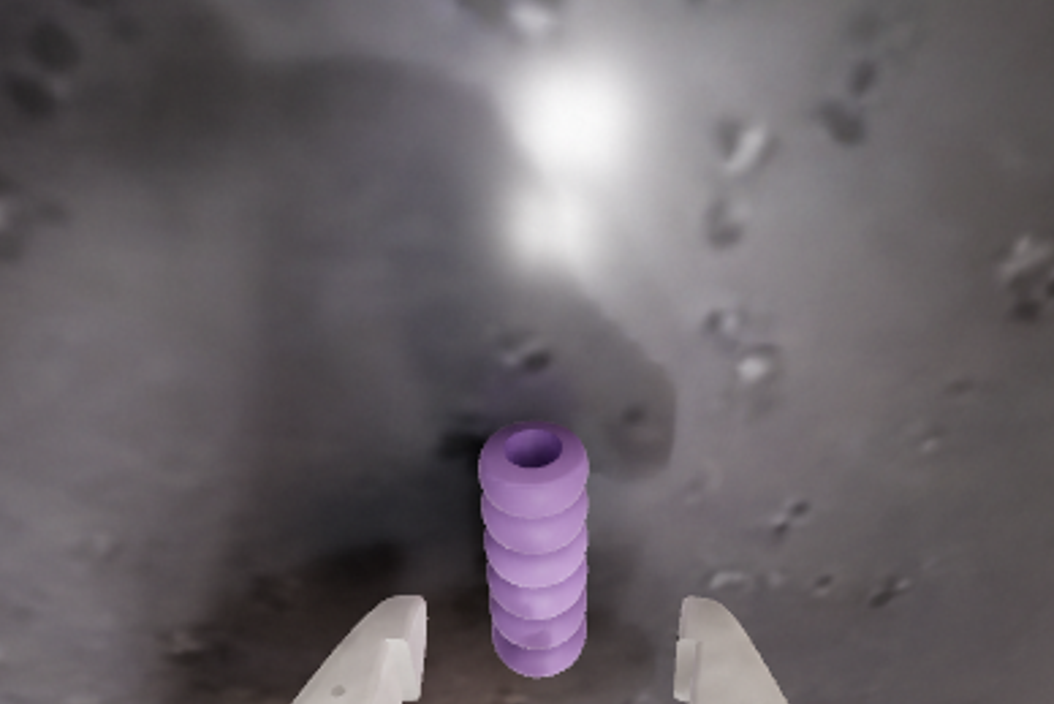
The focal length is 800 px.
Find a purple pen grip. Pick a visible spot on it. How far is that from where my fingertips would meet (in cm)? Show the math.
Where the fingertips would meet: at (533, 609), depth ≈ 10.1 cm
Purple pen grip: at (552, 602), depth ≈ 10.7 cm
Ahead = object depth − fingertip depth = 10.7 − 10.1 = 0.6 cm
Right of the fingertips ≈ 0.2 cm
Down from the fingertips ≈ 0.1 cm
Distance = √(ahead² + right² + down²) = √(0.6² + 0.2² + 0.1²) = 0.6 cm
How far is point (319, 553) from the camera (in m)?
0.116
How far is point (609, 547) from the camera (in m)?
0.123
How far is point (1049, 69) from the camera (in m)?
0.090
